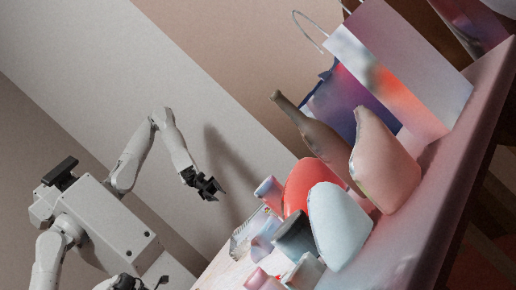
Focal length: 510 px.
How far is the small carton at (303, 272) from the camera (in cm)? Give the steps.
True span ≈ 5.3 cm
Edges: (295, 267), (317, 281)
Span in the image = √((317 - 295)² + (281 - 267)²) = 26 px
Distance = focal length × true span / span in the image = 510 × 5.3 / 26 = 104.0 cm
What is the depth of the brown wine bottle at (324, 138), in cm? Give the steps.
True span ≈ 7.3 cm
Edges: (312, 152), (334, 129)
Span in the image = √((334 - 312)² + (152 - 129)²) = 32 px
Distance = focal length × true span / span in the image = 510 × 7.3 / 32 = 116.3 cm
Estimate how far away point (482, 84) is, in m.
1.13
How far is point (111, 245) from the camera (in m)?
2.17
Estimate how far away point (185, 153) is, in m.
2.45
